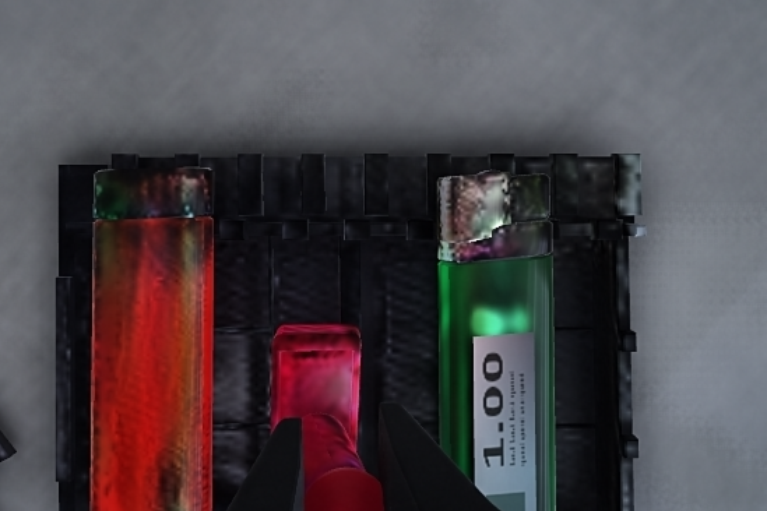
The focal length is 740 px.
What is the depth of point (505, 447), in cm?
12.8
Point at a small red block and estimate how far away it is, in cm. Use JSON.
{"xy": [333, 478], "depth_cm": 10.5}
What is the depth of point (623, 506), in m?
0.14
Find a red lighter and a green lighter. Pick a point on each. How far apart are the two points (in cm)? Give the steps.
Red lighter: pixel (148, 504), depth ≈ 12.8 cm
Green lighter: pixel (491, 365), depth ≈ 12.8 cm
Difference in the image plane ≈ 6.4 cm
Depth difference = 12.8 − 12.8 = 0.0 cm
Total distance = √(difference in the image plane² + depth difference²) = √(6.4² + 0.0²) = 6.4 cm
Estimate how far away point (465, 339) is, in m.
0.13
